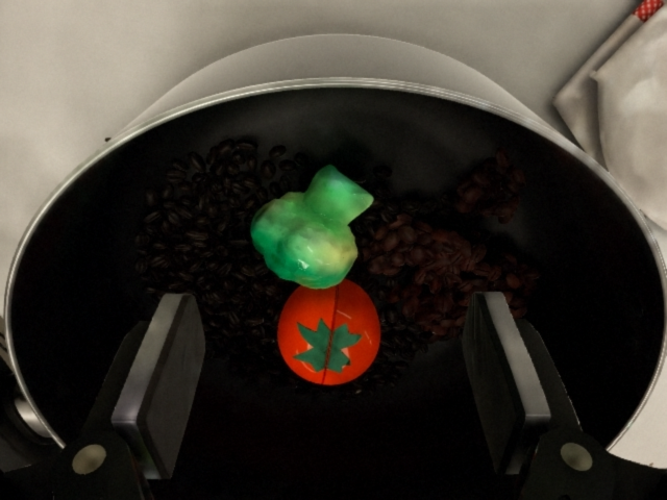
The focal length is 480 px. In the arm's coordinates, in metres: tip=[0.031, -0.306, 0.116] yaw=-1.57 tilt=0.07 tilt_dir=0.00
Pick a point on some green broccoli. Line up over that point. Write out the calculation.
Green broccoli: at (320, 251)
Spot straight below the gripper: (333, 133)
Error right in the picture ≈ -0.006 m
Error up in the picture ≈ -0.033 m
Picture right, in the arm's axes = (cos(yaw), sin(yaw)) = (cos(-1.57), sin(-1.57)) = (0.001, -1.000)
Picture up, in the arm's axes = (-sin(yaw), cos(yaw)) = (1.000, 0.001)
Move = error right · picture right + error up · picture up = -0.006 · (0.001, -1.000) + (-0.033) · (1.000, 0.001) = (-0.033, 0.006) m
Target = tip + move = (0.031, -0.306) + (-0.033, 0.006) = (-0.002, -0.300) m
Distance to move = √((-0.033)² + 0.006²) = 0.034 m
Lined up to begin with (within 0.02 m)? 0.034 ≥ 0.02, so no
